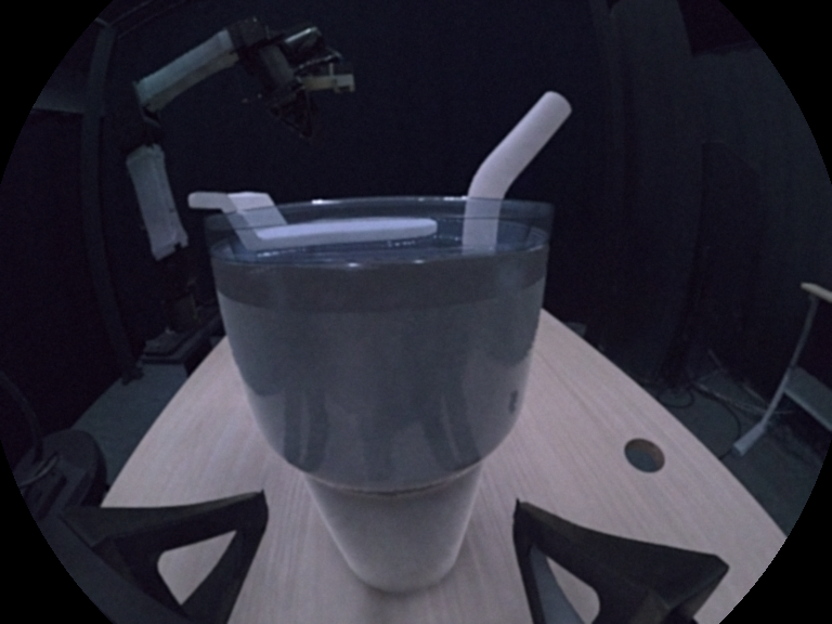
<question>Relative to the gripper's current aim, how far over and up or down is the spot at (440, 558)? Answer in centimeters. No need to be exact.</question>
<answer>2 cm to the right, 5 cm down</answer>
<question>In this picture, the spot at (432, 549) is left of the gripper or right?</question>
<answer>right</answer>
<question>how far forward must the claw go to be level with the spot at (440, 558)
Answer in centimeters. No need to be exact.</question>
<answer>2 cm</answer>
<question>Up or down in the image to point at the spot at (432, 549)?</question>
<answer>down</answer>
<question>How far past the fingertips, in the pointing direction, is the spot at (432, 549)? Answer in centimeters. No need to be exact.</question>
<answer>1 cm</answer>
